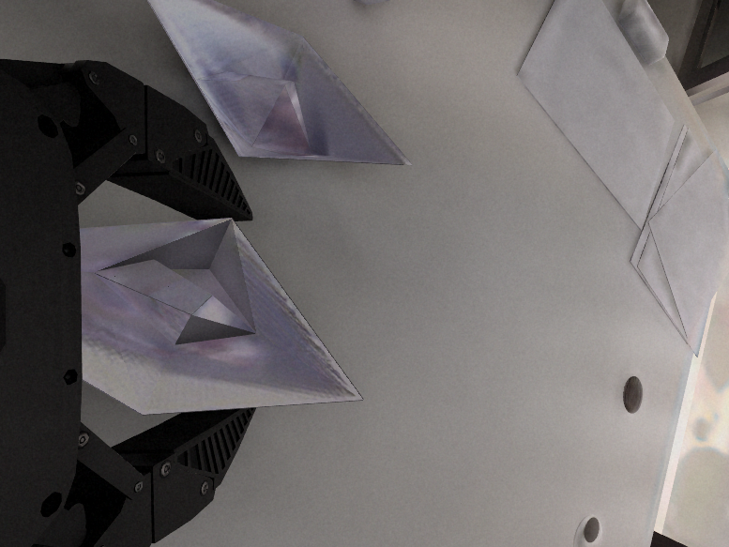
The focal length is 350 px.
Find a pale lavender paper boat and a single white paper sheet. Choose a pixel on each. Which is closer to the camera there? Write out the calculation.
Pale lavender paper boat: pixel (219, 340), depth: about 20.5 cm
Single white paper sheet: pixel (600, 83), depth: about 46.6 cm
Depths: 20.5 < 46.6
Closer to the camera: pale lavender paper boat
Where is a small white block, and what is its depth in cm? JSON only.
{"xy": [639, 13], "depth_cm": 47.7}
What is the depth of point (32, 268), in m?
0.061
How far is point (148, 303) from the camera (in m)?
0.169
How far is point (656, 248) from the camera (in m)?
0.526
